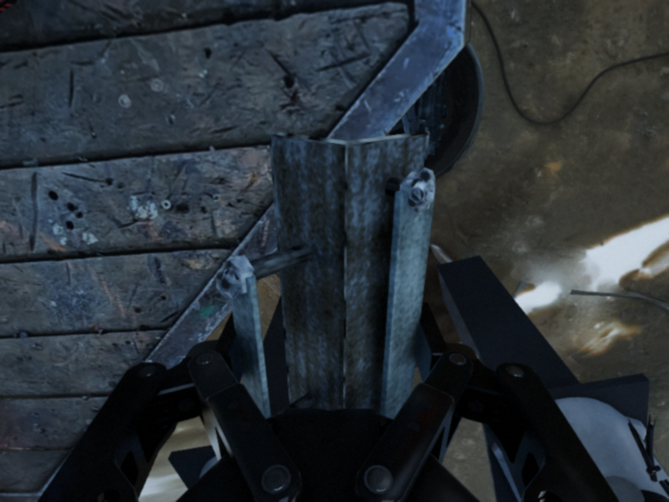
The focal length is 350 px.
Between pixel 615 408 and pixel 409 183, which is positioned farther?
pixel 615 408

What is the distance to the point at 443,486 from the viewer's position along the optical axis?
0.091 m

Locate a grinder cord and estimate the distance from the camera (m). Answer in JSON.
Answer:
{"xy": [658, 55], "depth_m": 0.812}

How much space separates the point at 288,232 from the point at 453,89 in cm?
72.7

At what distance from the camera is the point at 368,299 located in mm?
149

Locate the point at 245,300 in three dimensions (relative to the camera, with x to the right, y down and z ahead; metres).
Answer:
(-0.033, 0.018, 0.130)

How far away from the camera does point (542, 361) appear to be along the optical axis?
573 millimetres

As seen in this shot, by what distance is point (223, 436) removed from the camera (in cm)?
9.9

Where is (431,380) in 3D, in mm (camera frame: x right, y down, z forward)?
(33, 44, 120)

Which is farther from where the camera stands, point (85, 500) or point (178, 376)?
point (178, 376)

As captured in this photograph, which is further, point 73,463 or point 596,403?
point 596,403

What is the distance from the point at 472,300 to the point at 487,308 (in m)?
0.045

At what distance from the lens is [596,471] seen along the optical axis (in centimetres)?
9.1

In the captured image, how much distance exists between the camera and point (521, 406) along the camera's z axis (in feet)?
0.365

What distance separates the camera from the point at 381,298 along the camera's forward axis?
155 mm

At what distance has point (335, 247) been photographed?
0.436 feet

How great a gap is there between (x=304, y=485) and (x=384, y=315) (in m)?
0.082

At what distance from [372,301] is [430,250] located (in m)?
0.895
